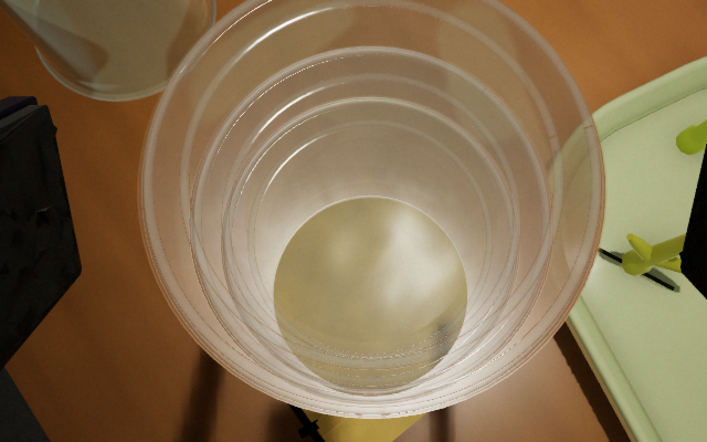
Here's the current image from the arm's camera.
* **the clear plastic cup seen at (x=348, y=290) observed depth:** 9.5 centimeters
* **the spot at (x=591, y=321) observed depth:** 27.3 centimeters
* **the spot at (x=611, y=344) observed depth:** 27.4 centimeters
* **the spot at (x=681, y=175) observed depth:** 28.5 centimeters
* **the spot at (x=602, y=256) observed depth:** 28.0 centimeters
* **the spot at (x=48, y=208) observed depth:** 8.4 centimeters
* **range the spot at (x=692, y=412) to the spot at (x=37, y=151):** 27.1 centimeters
